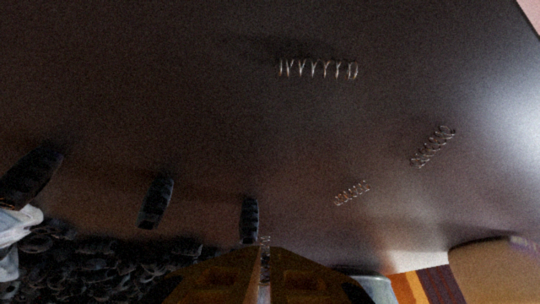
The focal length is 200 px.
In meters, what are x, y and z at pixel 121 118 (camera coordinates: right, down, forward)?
(-0.047, -0.011, 0.063)

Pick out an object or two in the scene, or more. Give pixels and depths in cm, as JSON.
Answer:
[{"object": "dark housing", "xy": [150, 203], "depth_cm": 7.4}]

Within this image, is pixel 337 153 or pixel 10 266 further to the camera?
pixel 10 266

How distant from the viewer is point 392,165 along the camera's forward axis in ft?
0.278

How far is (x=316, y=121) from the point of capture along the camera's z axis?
65 mm

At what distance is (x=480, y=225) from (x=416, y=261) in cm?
11.4

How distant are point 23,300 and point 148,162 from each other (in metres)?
0.333

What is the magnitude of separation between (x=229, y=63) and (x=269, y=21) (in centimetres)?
1.4

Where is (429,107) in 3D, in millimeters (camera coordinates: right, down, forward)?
(50, -14, 62)

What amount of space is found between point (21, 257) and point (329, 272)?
0.233 m

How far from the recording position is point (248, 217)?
0.309ft

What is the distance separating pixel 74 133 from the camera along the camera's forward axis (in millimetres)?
67

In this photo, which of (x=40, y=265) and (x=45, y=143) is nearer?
(x=45, y=143)

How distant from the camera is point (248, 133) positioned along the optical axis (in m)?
0.069

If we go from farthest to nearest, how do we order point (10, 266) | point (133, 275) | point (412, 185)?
point (133, 275) → point (10, 266) → point (412, 185)

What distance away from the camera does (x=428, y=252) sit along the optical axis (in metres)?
0.198

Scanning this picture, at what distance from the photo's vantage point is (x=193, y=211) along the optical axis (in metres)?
0.116

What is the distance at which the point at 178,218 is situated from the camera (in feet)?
0.404
